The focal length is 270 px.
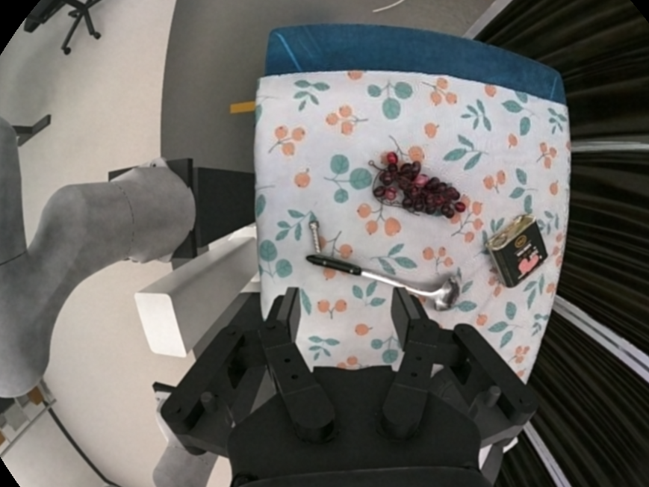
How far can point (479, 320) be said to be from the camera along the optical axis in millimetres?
439

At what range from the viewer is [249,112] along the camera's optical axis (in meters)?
1.011

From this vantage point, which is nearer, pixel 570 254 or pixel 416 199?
pixel 416 199

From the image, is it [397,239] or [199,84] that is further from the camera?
[199,84]

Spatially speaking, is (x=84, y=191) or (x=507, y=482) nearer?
(x=84, y=191)

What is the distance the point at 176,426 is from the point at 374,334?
16.76 inches

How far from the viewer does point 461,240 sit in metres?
0.409

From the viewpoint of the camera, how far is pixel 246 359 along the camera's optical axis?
11.5cm

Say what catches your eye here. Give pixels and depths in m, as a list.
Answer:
- black meat can (522, 260): 0.370 m
- ladle (446, 296): 0.387 m

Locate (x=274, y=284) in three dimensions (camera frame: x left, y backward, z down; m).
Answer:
(0.084, -0.443, 0.069)

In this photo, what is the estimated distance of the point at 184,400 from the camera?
0.075 meters

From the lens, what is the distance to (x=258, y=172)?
40.7cm

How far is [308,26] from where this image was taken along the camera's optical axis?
0.352 metres

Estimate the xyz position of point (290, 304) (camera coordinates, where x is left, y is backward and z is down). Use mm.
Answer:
(18, -140, 32)

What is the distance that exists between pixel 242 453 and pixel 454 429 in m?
0.066

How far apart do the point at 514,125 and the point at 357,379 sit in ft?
1.629

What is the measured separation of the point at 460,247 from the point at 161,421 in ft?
2.370

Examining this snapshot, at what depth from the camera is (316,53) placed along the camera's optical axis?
1.191 feet
